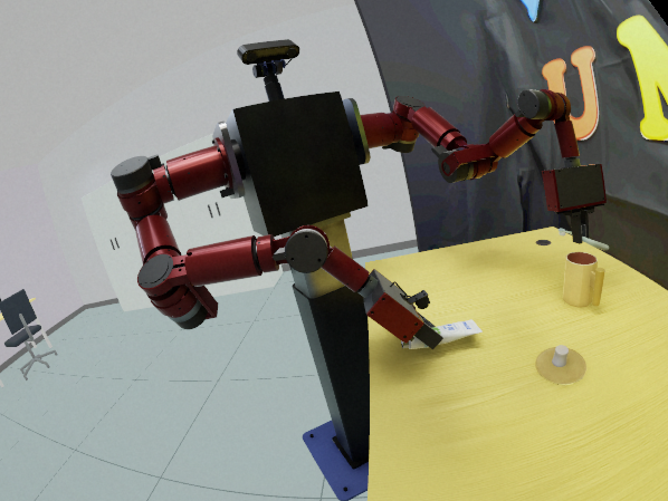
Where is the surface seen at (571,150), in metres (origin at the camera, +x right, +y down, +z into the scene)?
(0.486, -0.209, 0.471)

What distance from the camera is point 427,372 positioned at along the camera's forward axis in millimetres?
495

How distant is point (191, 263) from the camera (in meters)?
0.428

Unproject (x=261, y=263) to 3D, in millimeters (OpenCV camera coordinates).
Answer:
(-105, 19, 436)

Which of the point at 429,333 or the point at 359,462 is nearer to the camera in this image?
the point at 429,333

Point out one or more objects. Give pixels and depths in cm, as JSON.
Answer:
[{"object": "white toothpaste tube", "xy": [469, 325], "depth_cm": 52.9}, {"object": "round brown coaster", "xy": [557, 375], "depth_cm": 38.1}, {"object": "beige cup", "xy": [583, 269], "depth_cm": 49.6}]

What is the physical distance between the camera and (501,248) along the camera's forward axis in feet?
3.091

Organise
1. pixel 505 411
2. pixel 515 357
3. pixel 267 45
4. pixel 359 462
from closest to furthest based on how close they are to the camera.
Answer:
pixel 505 411 < pixel 515 357 < pixel 267 45 < pixel 359 462

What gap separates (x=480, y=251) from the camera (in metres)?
0.957

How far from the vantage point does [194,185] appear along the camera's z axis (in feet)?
2.125

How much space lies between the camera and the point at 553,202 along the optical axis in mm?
508

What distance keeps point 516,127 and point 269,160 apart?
1.833 ft

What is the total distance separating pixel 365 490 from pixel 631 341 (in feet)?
3.213

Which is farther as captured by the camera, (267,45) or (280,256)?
(267,45)

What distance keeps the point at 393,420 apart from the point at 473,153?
593 millimetres

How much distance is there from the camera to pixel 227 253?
1.409 ft

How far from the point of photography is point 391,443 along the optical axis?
0.366 m

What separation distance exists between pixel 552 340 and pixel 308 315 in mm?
625
